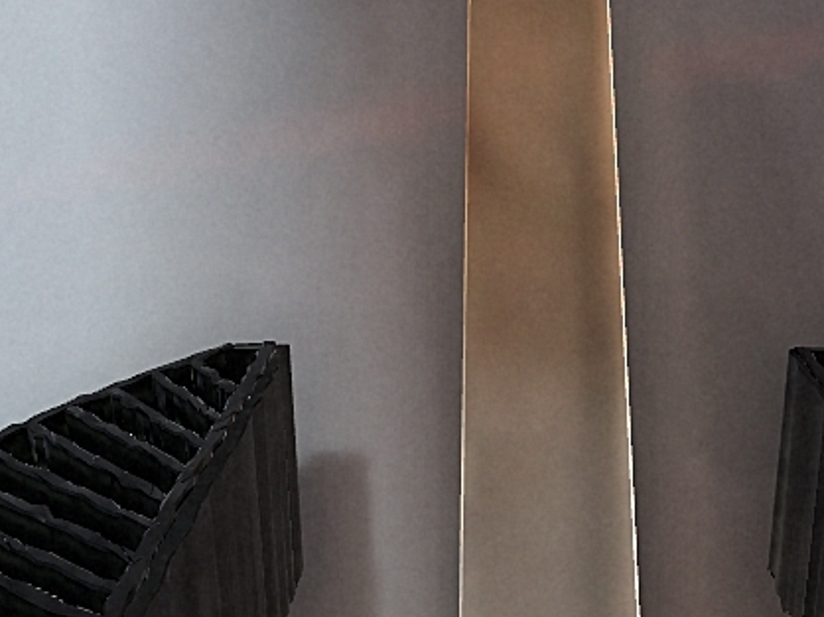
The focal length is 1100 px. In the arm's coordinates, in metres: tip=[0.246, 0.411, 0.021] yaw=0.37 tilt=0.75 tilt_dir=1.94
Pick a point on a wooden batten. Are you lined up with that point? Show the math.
Wooden batten: pixel (562, 298)
Where the gripper would land if it went straight down: (532, 488)
Gap right in the picture ~ 0.003 m
Gap up in the picture ~ 0.017 m
Picture right, in the arm's axes = (cos(yaw), sin(yaw)) = (cos(0.37), sin(0.37)) = (0.932, 0.362)
Picture up, in the arm's axes = (-sin(yaw), cos(yaw)) = (-0.362, 0.932)
Move = gap right * picture right + gap up * picture up = 0.003 * (0.932, 0.362) + 0.017 * (-0.362, 0.932) = (-0.003, 0.017) m
Goal = tip + move = (0.246, 0.411) + (-0.003, 0.017) = (0.243, 0.428) m
Distance to move = sqrt((-0.003)**2 + 0.017**2) = 0.017 m
Lined up (within 0.02 m)? 0.017 < 0.02, so yes
